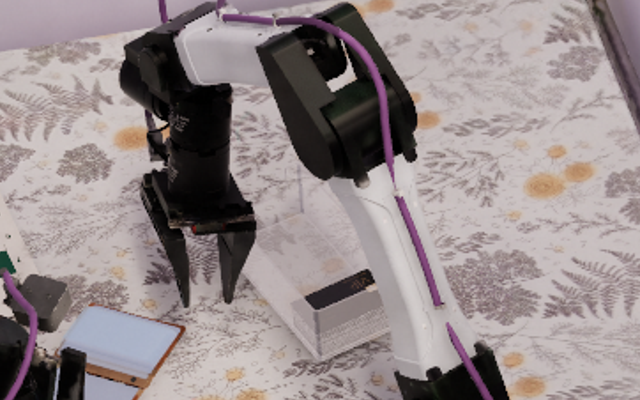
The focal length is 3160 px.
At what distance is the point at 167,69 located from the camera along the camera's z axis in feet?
9.30

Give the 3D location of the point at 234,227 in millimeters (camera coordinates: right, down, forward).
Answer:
(-79, 25, 2921)

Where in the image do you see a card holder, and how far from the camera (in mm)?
[122, 354], 2987 mm

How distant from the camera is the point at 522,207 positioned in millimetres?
3134

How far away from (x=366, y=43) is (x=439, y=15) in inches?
28.49

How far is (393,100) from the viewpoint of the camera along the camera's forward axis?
2.65 metres

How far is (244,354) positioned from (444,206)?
28.1 cm

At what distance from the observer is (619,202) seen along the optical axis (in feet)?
10.27

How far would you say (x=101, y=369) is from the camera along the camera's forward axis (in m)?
2.99

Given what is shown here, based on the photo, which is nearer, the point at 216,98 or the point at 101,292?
the point at 216,98

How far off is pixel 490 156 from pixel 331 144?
0.59m

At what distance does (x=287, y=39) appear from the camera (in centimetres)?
264.2

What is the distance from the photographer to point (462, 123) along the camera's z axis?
323.9cm

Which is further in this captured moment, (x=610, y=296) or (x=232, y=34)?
(x=610, y=296)

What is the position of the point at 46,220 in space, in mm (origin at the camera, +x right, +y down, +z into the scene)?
(-274, 20, 3164)

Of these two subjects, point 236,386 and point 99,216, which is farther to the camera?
point 99,216

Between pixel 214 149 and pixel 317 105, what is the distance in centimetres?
29.1

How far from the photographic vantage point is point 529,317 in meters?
3.01
